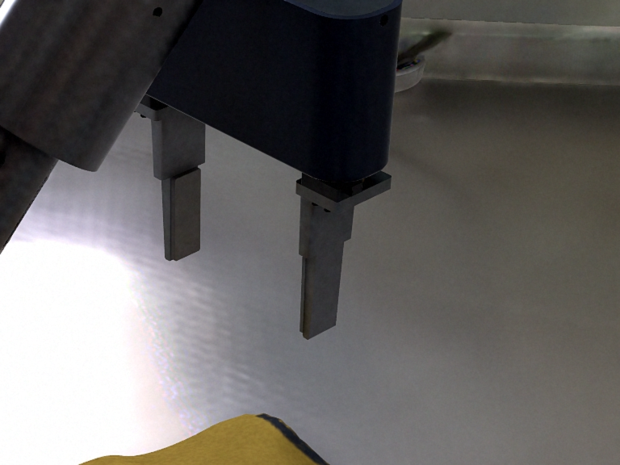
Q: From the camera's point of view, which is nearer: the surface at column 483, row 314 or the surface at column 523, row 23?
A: Should be the surface at column 483, row 314.
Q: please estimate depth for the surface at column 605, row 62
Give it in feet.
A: Looks like 5.1 feet.
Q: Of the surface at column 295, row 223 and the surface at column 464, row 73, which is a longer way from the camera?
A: That's the surface at column 464, row 73.
